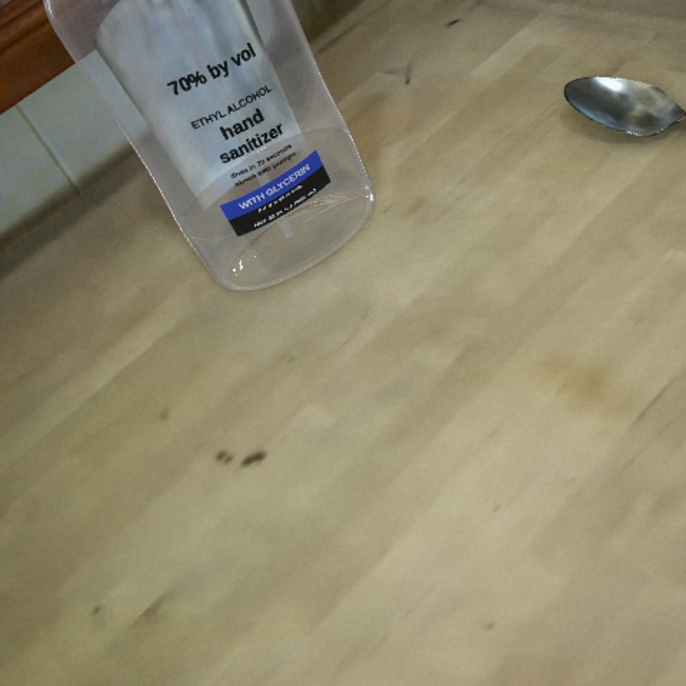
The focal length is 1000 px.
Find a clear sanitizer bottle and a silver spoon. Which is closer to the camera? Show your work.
Clear sanitizer bottle: pixel (273, 126), depth ~ 47.8 cm
Silver spoon: pixel (620, 106), depth ~ 54.3 cm
Compare the depths: 47.8 < 54.3
Closer to the camera: clear sanitizer bottle
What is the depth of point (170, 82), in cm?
44.4
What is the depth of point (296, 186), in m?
0.502
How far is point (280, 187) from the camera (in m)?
0.497
